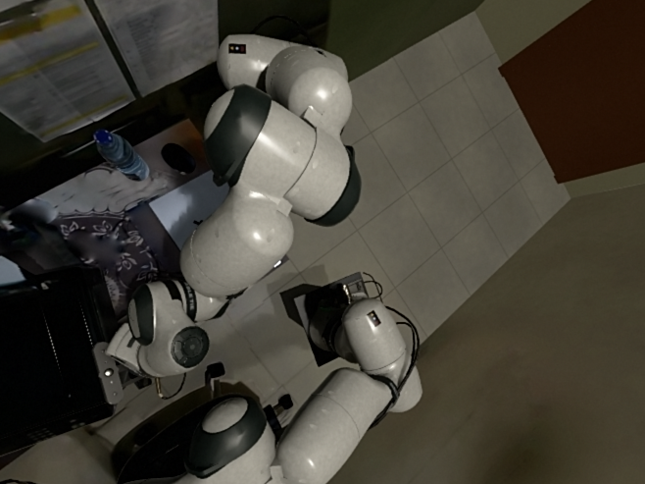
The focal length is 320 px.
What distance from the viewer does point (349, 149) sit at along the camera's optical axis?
46.2 centimetres

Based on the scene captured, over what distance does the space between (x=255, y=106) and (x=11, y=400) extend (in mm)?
745

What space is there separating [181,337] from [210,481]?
0.727ft

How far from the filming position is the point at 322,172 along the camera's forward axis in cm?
39.9

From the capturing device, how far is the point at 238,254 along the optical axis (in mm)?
385

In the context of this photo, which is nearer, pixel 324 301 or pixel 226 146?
pixel 226 146

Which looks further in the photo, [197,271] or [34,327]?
[34,327]

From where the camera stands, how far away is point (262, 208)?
0.388m

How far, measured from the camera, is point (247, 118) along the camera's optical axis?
0.351m

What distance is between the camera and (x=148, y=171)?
2.910ft

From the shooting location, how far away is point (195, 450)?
17.36 inches

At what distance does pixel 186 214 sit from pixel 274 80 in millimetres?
559

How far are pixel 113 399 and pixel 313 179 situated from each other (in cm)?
57.7

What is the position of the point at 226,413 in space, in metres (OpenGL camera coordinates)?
(-0.139, -0.248, -0.462)

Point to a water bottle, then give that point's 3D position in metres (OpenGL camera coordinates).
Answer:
(129, 167), at (-0.454, 0.176, -0.785)

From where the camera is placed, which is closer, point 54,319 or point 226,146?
point 226,146

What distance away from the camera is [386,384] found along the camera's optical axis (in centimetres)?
58.6

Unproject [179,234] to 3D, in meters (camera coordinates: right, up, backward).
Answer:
(-0.392, 0.022, -0.899)
